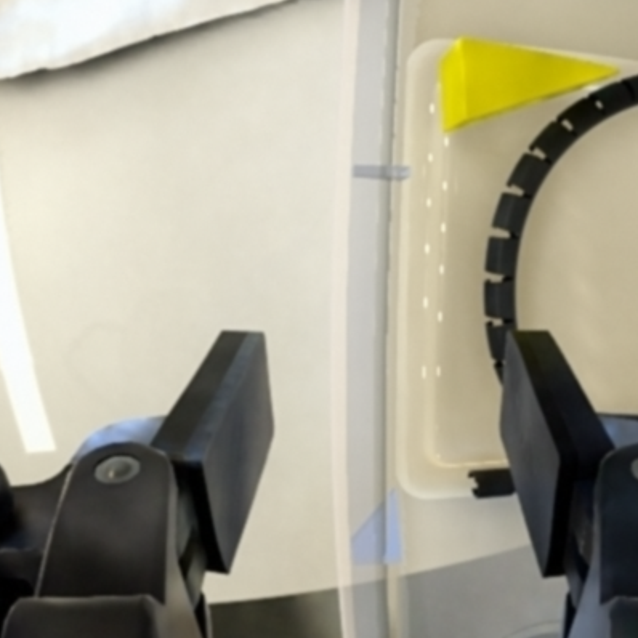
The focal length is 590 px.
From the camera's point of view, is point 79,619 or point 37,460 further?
point 37,460

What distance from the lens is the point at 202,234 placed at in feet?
0.621

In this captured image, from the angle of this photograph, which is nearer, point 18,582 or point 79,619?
point 79,619

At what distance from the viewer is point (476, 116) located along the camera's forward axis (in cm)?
14.8

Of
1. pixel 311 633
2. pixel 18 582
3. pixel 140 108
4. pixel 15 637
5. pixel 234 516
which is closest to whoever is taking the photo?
pixel 15 637

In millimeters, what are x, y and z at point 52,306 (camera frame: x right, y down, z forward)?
(-95, -2, 194)

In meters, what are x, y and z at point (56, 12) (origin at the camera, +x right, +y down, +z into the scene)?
(-0.094, -0.101, 0.170)

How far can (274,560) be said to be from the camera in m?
0.213

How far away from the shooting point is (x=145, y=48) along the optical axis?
0.177 meters

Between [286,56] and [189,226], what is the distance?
0.210ft

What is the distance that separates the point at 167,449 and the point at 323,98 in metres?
0.144

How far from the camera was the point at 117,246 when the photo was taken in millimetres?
190

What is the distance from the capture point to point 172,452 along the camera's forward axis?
0.220 feet

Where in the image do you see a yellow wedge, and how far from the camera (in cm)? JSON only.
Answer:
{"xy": [483, 84], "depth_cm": 14.6}

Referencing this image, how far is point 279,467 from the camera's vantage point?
0.205 meters

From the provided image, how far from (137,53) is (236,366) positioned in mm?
140

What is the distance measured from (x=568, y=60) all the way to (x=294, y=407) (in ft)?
0.467

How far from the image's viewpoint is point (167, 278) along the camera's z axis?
19.2cm
